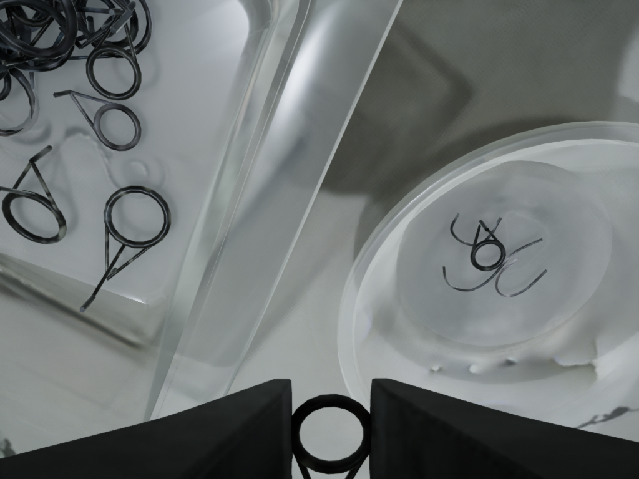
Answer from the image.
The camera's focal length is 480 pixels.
[request] Guess how far the dark hardware near <133, 60> is from the lens.
[reply] About 13.5 cm.
[request] Between the surface at <490, 231> and the dark hardware near <133, 60>, what's the distance?
[reply] The distance is about 12.4 cm.
[request] How far is the surface at <587, 433> from where the picture was taken?
[reply] 2.9 cm.
